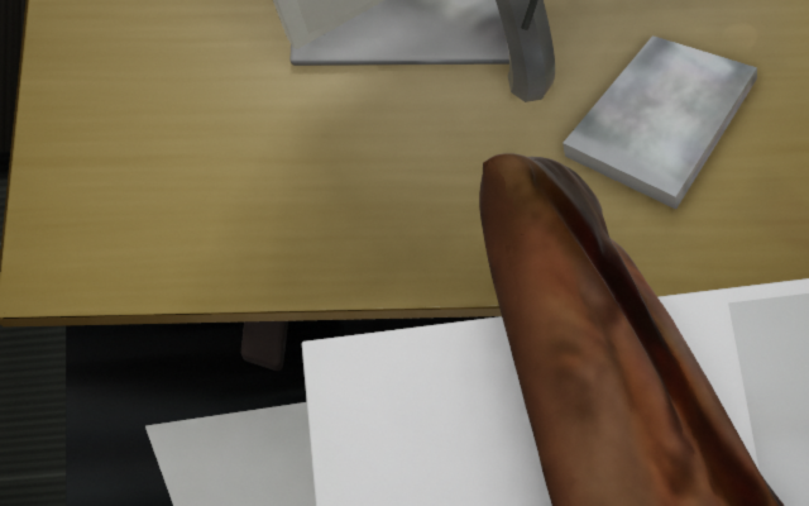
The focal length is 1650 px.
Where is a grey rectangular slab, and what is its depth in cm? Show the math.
Location: (657, 139)
Edges: (616, 180), (698, 49)
Span in the image = √((698 − 616)² + (180 − 49)²) = 155 px
Actual span ≈ 15.4 cm
Distance from the camera = focal length × actual span ÷ span in the image = 1650 × 15.4 ÷ 155 = 163.9 cm
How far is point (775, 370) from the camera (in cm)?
118.7
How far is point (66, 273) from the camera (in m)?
1.571
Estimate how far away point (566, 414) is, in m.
1.055
